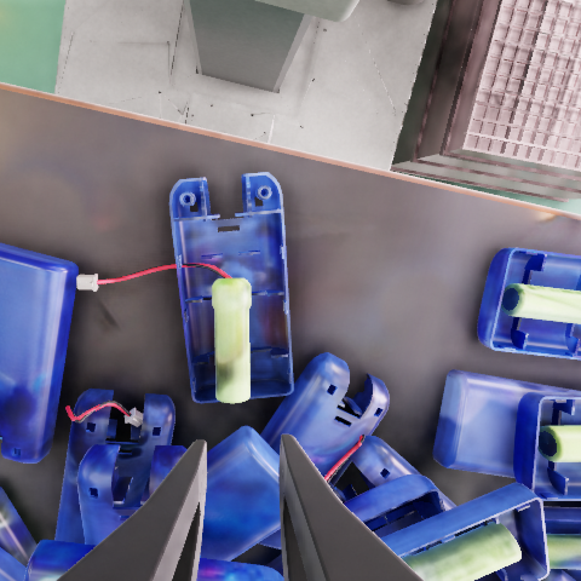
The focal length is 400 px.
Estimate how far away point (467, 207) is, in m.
0.168
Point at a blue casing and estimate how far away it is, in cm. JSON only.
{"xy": [472, 400], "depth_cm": 17.1}
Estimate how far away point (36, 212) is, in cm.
16.1
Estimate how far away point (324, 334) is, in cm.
17.7
